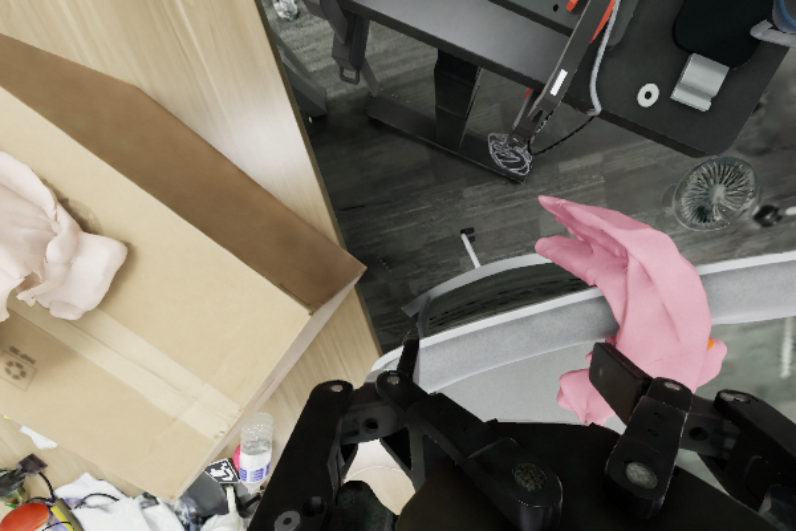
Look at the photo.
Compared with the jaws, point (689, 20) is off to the right.
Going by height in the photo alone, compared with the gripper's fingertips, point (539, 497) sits lower.
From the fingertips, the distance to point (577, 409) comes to 0.217 m.
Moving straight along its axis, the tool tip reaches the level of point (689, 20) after 0.205 m.
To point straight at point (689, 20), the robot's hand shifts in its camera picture up.
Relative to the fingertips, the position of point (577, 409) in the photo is lower.
